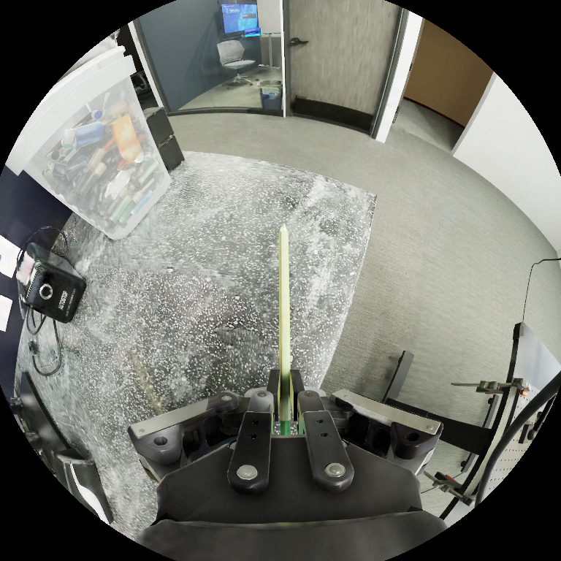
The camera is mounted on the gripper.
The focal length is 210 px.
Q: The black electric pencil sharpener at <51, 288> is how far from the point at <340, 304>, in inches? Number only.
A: 15.3
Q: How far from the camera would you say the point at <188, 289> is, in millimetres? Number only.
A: 223
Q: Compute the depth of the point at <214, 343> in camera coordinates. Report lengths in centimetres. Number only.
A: 20.1
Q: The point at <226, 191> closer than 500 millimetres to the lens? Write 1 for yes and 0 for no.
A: 1
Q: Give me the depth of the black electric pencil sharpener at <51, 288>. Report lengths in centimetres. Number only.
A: 15.9
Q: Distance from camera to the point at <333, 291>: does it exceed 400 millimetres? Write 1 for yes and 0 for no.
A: 0
